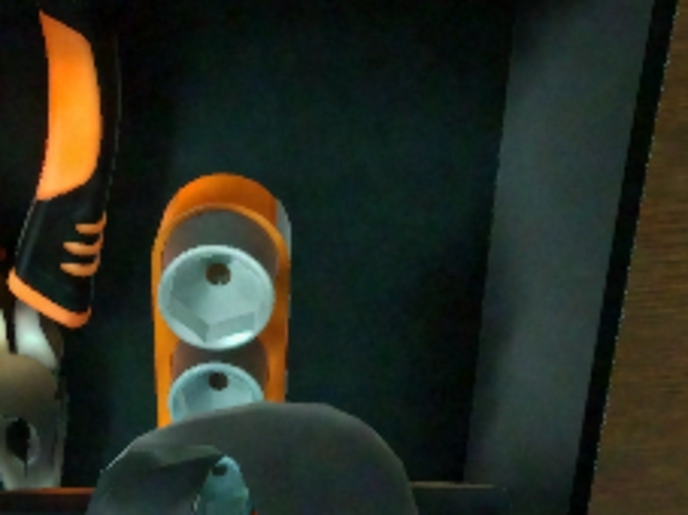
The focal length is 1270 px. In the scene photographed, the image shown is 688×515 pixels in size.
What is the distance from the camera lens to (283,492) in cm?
6.5

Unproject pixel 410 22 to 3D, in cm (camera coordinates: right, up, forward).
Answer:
(1.3, 4.5, 24.2)

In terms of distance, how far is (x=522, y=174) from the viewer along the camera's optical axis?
23.8 cm

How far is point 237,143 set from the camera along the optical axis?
252mm

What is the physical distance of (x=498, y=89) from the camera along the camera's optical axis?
9.87 inches

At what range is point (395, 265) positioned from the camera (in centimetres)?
26.8

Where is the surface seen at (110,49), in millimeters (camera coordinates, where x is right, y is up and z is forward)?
(-42, 38, 225)

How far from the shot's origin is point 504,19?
0.799ft

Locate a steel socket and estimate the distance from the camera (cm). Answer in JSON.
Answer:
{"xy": [219, 268], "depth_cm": 18.6}

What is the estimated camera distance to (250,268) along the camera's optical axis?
167 mm

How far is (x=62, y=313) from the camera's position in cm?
24.8
